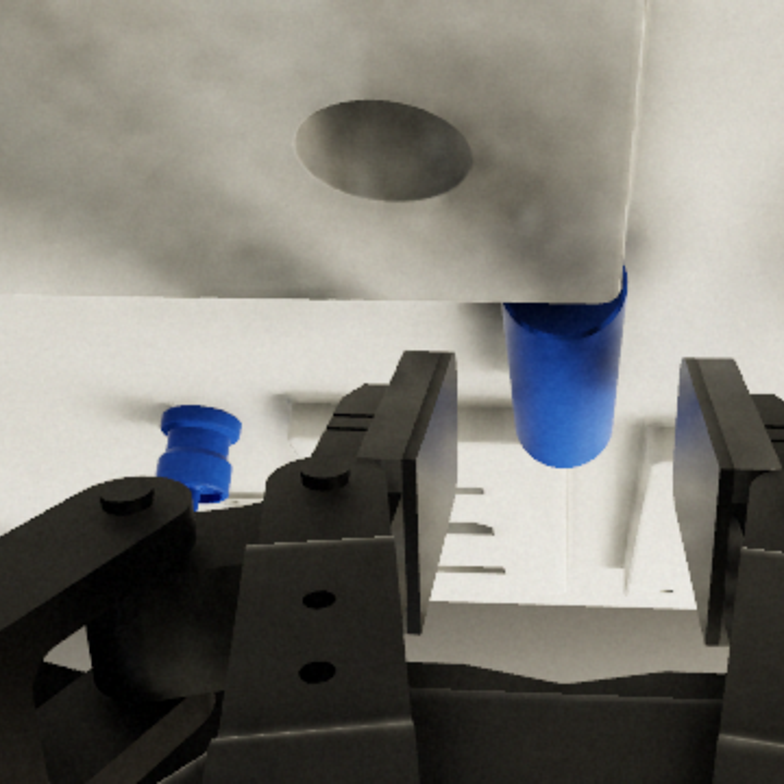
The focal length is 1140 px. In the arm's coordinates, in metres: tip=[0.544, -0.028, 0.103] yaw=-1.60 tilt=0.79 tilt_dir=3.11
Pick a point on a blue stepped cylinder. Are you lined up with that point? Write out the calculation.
Blue stepped cylinder: pixel (210, 430)
Going straight down, the gripper lands at: (566, 392)
Error right in the picture ≈ -0.066 m
Error up in the picture ≈ -0.052 m
Picture right, in the arm's axes = (cos(yaw), sin(yaw)) = (cos(-1.60), sin(-1.60)) = (-0.029, -1.000)
Picture up, in the arm's axes = (-sin(yaw), cos(yaw)) = (1.000, -0.029)
Move = error right × picture right + error up × picture up = -0.066 × (-0.029, -1.000) + (-0.052) × (1.000, -0.029) = (-0.050, 0.068) m
Target = tip + move = (0.544, -0.028) + (-0.050, 0.068) = (0.494, 0.040) m
Distance to move = √((-0.050)² + 0.068²) = 0.084 m
Lined up (within 0.02 m)? 0.084 ≥ 0.02, so no
